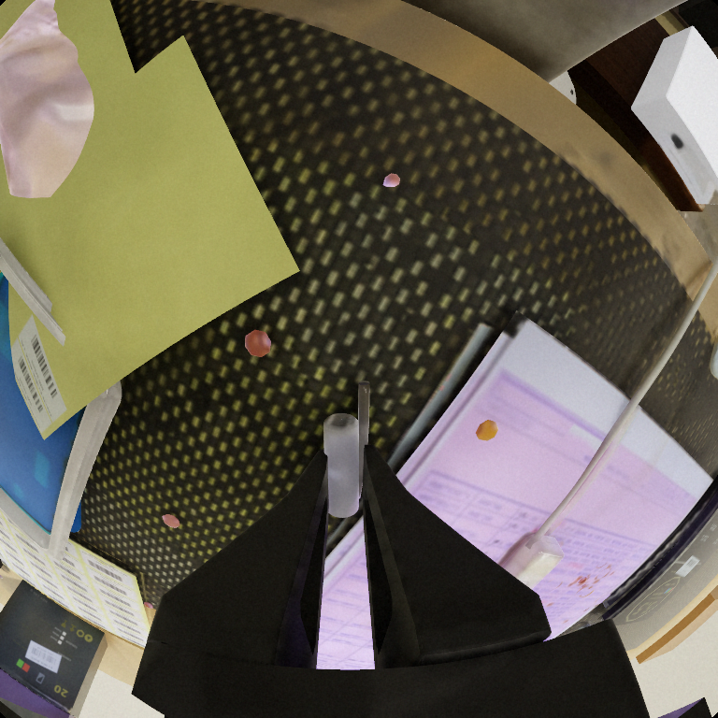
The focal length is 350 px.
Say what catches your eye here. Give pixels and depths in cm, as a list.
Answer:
- purple black cardboard box [73, 629]: 16.9 cm
- stained paper forms [570, 410]: 10.8 cm
- crumpled plastic wrapper [35, 152]: 6.0 cm
- small translucent cylinder [351, 432]: 9.9 cm
- small reddish disc [255, 341]: 9.8 cm

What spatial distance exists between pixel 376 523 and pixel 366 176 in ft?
0.29

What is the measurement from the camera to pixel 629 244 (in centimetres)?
9.3

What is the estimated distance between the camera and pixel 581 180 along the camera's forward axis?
0.09m

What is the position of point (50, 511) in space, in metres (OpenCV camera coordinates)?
(-0.166, 0.082, 0.121)

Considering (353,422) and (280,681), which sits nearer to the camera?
(280,681)

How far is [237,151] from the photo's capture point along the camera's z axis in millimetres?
66

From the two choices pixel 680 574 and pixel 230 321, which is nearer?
pixel 230 321

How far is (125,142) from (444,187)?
0.09 metres

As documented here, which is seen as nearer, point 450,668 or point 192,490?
point 450,668

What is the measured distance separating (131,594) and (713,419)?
0.36 meters

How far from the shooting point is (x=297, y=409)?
0.11 metres

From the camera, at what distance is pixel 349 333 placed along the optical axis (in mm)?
102

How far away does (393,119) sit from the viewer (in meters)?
0.08

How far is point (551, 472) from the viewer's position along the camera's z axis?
0.12 metres

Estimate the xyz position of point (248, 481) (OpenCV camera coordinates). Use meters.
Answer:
(-0.041, 0.045, 0.119)

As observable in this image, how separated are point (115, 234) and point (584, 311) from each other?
146 millimetres

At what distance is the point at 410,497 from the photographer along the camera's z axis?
0.07m
